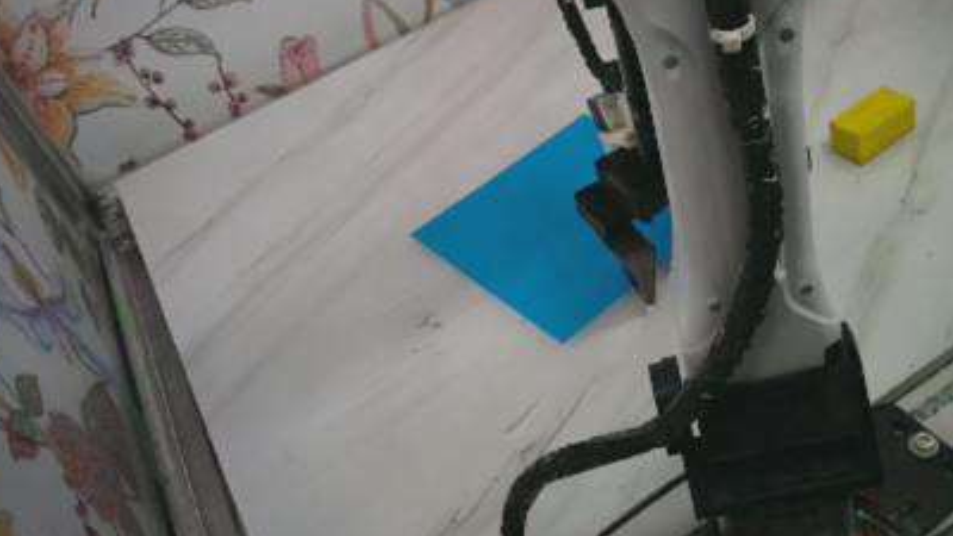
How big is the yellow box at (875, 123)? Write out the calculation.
True span ≈ 6.9 cm
Edge pixels: (833, 152), (914, 98)
Span in pixels = √((914 - 833)² + (152 - 98)²) = 97 px
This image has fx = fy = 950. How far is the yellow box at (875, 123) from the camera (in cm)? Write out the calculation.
Distance from the camera = focal length · true span / span in pixels = 950 · 6.9 / 97 = 67.6 cm
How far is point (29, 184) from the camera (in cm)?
92.6
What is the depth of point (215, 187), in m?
0.917
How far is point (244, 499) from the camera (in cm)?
61.0
